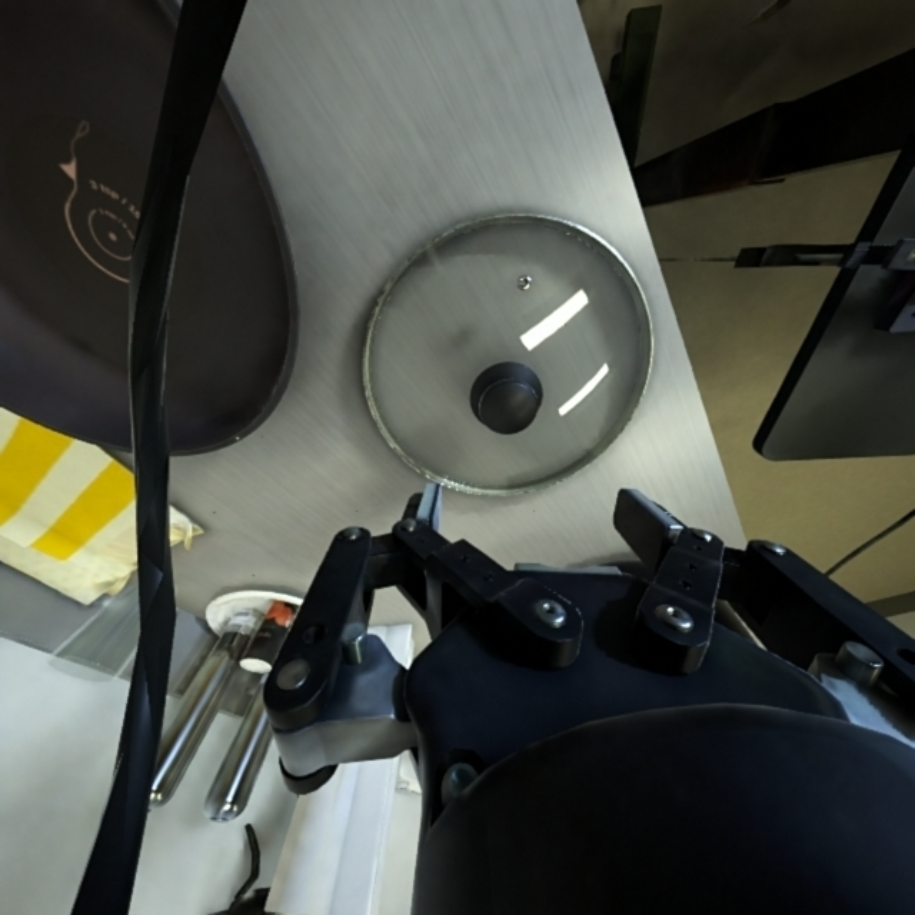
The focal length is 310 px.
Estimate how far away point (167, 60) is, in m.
0.179
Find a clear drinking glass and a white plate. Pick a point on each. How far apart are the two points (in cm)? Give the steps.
Clear drinking glass: at (109, 635), depth ≈ 39.9 cm
White plate: at (220, 616), depth ≈ 50.7 cm
Gap across the image ≈ 6.8 cm
Depth gap = 50.7 - 39.9 = 10.8 cm
Distance = √(gap across the image² + depth gap²) = √(6.8² + 10.8²) = 12.8 cm
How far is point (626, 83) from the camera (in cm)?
74.7
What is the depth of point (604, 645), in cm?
6.9
